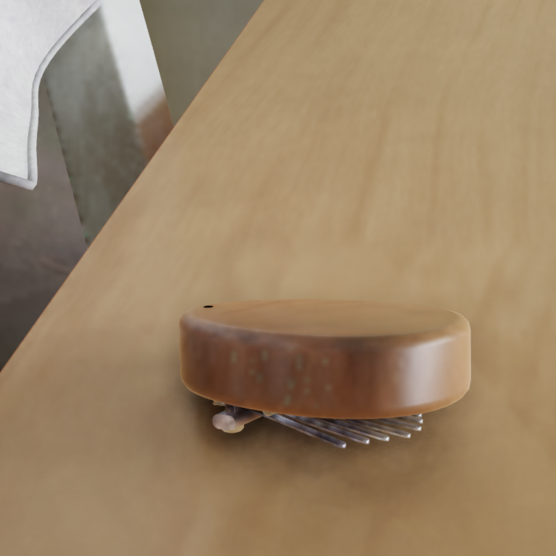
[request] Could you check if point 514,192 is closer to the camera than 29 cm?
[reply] nope
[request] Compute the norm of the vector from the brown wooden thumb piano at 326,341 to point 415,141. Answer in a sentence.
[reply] The actual distance between the brown wooden thumb piano at 326,341 and point 415,141 is close to 20 cm.
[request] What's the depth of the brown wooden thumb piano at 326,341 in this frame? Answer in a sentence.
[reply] The z-distance from the camera to the brown wooden thumb piano at 326,341 is 25 cm.
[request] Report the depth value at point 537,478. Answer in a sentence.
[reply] Point 537,478 sits 27 cm from the camera.
